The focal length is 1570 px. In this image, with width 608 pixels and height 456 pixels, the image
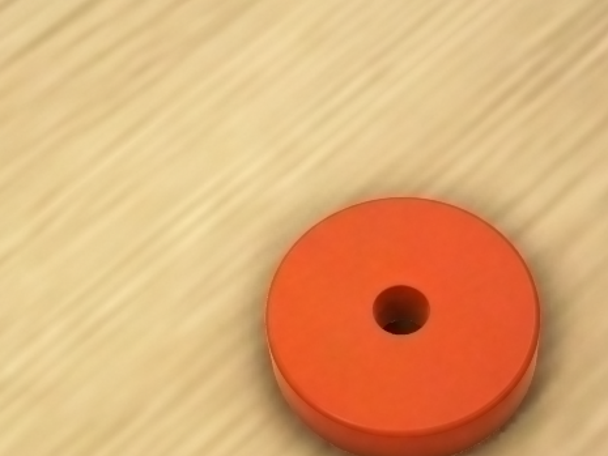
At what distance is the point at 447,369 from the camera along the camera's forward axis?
203 millimetres

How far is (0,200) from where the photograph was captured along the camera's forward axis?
0.234 meters

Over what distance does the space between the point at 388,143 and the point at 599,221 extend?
33 mm

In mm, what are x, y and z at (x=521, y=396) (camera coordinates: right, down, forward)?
(28, 22, 208)

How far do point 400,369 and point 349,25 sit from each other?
66 millimetres

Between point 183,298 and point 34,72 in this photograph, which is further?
point 34,72

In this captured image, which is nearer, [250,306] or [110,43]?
[250,306]

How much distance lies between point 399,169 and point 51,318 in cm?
5.5

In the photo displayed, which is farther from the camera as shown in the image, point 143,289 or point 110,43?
point 110,43

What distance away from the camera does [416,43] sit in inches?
9.58

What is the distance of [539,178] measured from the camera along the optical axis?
0.229 metres

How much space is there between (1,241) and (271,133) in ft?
0.142

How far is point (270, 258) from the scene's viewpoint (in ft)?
0.740

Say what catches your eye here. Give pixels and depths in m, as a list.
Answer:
- orange disc (388, 243): 0.213 m

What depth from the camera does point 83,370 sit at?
8.60 inches

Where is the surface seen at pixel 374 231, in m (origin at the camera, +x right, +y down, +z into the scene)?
(0.010, 0.001, 0.215)

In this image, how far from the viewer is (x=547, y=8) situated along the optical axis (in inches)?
9.64

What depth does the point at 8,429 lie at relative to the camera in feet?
0.704
